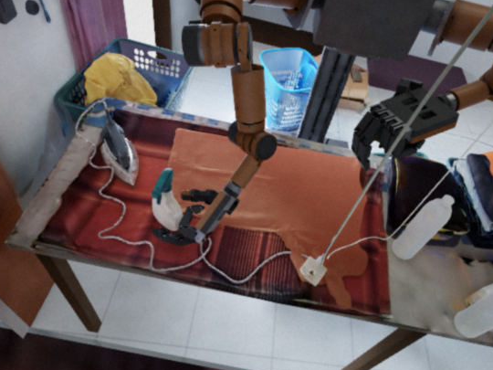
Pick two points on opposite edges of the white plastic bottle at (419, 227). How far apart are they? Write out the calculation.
Real size ≈ 7.3 cm
Opposite edges: (412, 220), (430, 238)
Size in the image = sqrt((430 - 412)^2 + (238 - 220)^2) = 25 px
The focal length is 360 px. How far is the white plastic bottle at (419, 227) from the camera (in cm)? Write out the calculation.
Depth = focal length * real size / size in the image = 360 * 7.3 / 25 = 105.1 cm
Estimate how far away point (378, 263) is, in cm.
114.2
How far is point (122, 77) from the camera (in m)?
1.685
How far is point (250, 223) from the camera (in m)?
1.145
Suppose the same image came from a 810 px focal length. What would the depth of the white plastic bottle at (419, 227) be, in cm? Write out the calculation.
Depth = focal length * real size / size in the image = 810 * 7.3 / 25 = 236.5 cm
